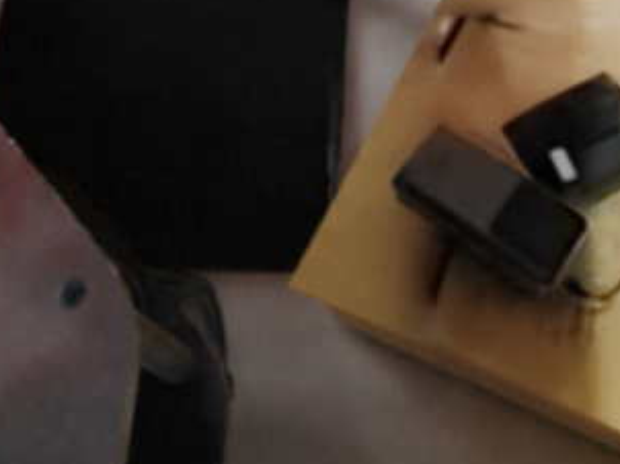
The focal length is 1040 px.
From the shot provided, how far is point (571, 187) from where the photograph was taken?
28.59 inches

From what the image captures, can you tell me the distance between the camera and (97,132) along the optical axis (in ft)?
3.052

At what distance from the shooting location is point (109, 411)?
16.51 inches

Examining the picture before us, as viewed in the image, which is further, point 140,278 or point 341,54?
point 341,54

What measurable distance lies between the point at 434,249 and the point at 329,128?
0.182m

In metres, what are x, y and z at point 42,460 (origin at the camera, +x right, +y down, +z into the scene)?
(-0.102, 0.087, 0.418)

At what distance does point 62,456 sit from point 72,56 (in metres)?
0.610

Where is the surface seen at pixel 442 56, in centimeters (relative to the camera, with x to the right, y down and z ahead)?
(10.3, -13.7, 80.5)

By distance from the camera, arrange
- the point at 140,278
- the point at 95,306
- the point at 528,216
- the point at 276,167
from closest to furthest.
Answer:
the point at 95,306 < the point at 140,278 < the point at 528,216 < the point at 276,167

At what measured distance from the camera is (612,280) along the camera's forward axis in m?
0.723

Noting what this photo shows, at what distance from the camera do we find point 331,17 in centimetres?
92.3

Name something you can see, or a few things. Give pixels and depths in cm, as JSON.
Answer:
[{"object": "cable", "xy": [577, 286], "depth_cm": 71.3}]

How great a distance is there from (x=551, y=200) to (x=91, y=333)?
0.380m

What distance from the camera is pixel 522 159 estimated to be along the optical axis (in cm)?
74.2

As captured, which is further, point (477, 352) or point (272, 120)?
point (272, 120)

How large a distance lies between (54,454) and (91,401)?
0.93 inches

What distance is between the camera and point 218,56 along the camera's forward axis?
3.058 ft

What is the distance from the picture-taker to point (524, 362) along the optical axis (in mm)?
718
